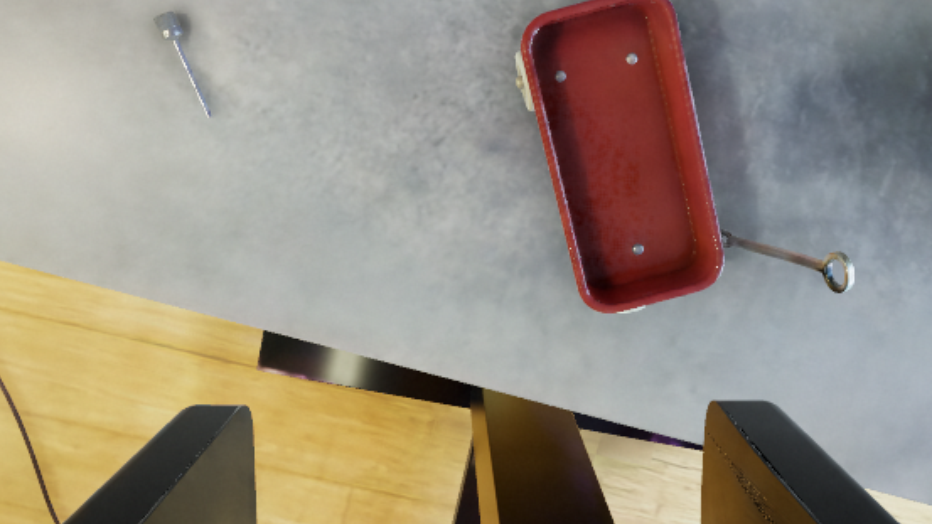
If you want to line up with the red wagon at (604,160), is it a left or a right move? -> right
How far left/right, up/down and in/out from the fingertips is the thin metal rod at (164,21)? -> 4.3 inches left, 3.0 inches up and 8.0 inches forward
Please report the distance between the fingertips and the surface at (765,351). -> 10.4 inches
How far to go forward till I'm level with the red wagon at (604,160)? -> 7.8 inches
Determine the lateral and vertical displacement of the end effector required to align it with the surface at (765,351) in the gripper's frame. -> 4.4 inches right and 1.9 inches down
